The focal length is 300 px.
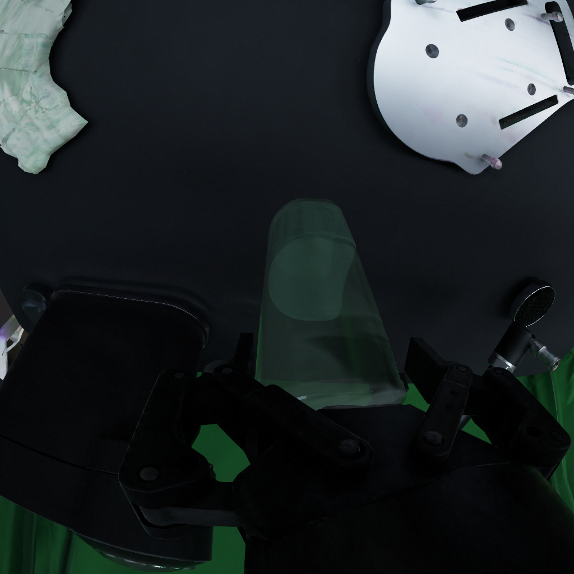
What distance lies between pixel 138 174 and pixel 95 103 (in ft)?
0.294

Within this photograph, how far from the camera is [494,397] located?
0.103 metres

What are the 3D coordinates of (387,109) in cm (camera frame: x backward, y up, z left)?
(-20.6, 14.9, -8.4)

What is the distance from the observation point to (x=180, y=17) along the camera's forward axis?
16.4 cm

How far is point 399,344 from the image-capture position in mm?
439

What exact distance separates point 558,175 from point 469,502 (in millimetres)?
429

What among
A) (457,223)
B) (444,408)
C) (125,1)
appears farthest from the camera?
(457,223)

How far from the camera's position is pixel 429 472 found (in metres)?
0.061

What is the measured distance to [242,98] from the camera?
219mm

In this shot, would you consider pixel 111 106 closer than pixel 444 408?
No

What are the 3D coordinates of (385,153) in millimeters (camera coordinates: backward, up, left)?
(-253, 128, -95)

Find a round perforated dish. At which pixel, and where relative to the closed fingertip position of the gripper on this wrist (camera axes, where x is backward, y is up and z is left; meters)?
(514, 307), offset (-0.187, 0.001, -0.321)

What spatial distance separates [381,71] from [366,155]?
0.085 m

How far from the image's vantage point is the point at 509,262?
0.338 metres

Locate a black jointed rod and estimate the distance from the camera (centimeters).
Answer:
(513,339), 22.5 centimeters

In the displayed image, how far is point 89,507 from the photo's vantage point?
0.497 feet

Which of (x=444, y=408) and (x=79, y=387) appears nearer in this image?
(x=444, y=408)

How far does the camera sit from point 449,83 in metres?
0.186

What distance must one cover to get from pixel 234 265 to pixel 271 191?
10.0 centimetres
